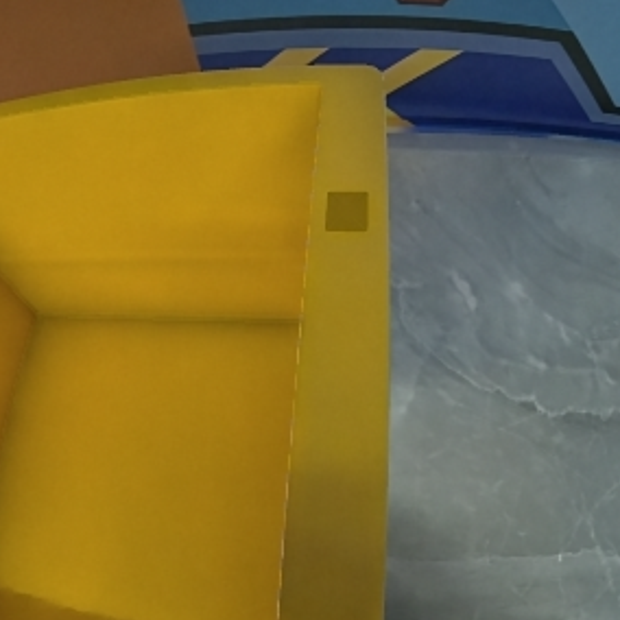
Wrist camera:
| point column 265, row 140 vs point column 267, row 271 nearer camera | point column 265, row 140 |
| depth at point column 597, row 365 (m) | 0.269 |
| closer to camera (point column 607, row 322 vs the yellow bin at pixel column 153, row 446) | yellow bin at pixel column 153, row 446 |
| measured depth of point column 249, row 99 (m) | 0.084 |
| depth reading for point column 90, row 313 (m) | 0.153 |
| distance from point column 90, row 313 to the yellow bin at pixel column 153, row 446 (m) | 0.049 |
